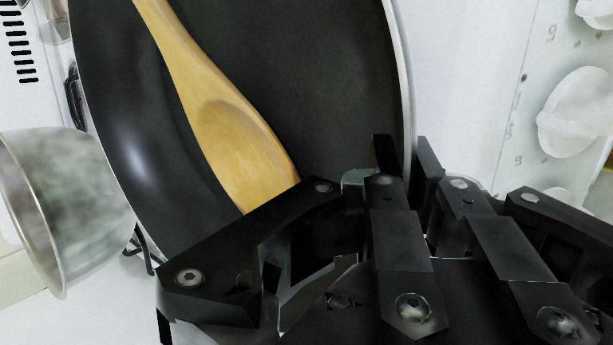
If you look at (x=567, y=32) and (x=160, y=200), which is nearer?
(x=567, y=32)

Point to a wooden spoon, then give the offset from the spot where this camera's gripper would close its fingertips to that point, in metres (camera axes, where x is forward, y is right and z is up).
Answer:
(214,110), offset (0.067, -0.087, 0.029)

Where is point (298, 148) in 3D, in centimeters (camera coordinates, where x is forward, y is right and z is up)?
(22.9, -0.5, 1.3)

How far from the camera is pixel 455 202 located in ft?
0.387

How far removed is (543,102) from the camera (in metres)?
0.232

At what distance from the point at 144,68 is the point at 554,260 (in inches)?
11.12

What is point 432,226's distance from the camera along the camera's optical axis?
0.131 metres

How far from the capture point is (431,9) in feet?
0.675

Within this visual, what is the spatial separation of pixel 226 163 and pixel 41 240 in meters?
0.337

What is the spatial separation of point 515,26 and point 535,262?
0.474 feet

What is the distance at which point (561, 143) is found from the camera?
231 millimetres

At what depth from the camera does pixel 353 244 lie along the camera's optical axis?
0.125 m

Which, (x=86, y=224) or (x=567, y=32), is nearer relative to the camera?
(x=567, y=32)

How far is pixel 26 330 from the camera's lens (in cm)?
53.1

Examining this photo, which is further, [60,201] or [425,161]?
[60,201]

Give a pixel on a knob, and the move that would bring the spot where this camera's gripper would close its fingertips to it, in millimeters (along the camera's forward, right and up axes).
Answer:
[570, 121], offset (41, 97, 20)

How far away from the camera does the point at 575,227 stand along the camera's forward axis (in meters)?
0.109

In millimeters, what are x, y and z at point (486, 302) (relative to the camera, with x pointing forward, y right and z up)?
(88, 37, -27)

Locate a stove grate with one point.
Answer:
[72,78]

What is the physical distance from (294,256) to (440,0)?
0.479ft
